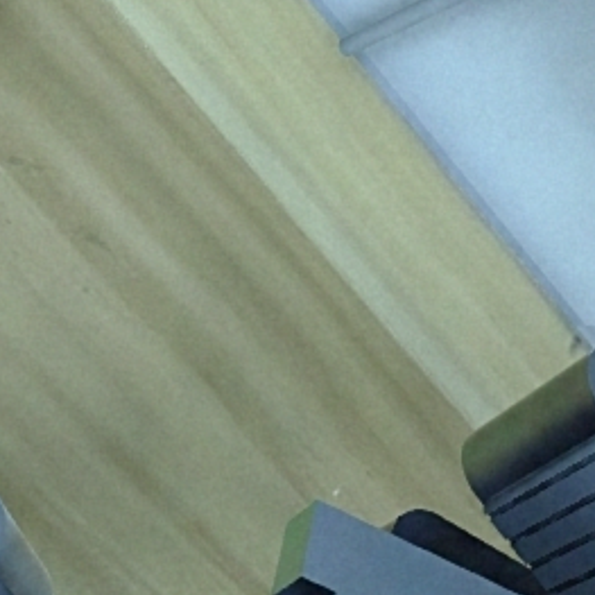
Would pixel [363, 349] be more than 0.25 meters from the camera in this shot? yes
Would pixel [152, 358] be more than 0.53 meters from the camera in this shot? no
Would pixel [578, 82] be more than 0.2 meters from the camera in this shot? yes
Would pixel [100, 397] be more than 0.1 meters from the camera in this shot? yes
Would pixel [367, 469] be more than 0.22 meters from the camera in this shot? yes
